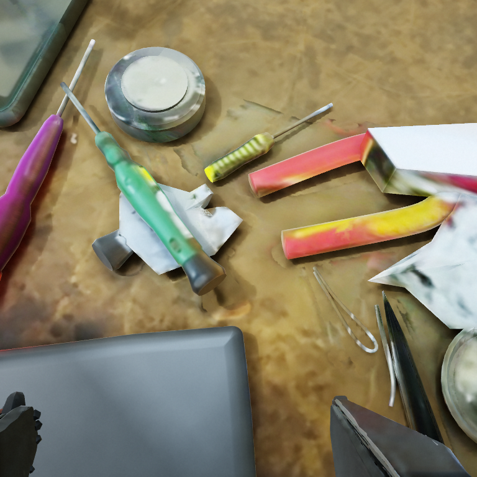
<question>Move the jaws to point at the small screwdriver at <232, 163>: how far each way? Use inches. Use signs: + is left and up.</question>
<answer>(-0.2, +0.2)</answer>
<question>Is my end effector aligned on the green handled screwdriver at <204, 267> inside 2 inches?</question>
<answer>Yes.</answer>
<question>What distance is the pliers at <355, 230> from the robot's fingertips? Use inches.</question>
<answer>7.4</answer>
<question>Is the round grey tin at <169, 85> within 0.9 inches of the gripper's line of approach?</question>
<answer>No.</answer>
<question>to reach the black tapered strip do the jaws go right?</question>
<answer>Yes.</answer>
<question>How should the jaws travel relative to themselves to get to the white block? Use inches. Use signs: + is left and up and forward.</question>
<answer>(-4.0, +0.2, +6.9)</answer>
<question>Camera distance of the black tapered strip? Use inches.</question>
<answer>9.3</answer>
<question>is the purple screwdriver at <27, 180> more right than the gripper fingers</question>
<answer>No.</answer>
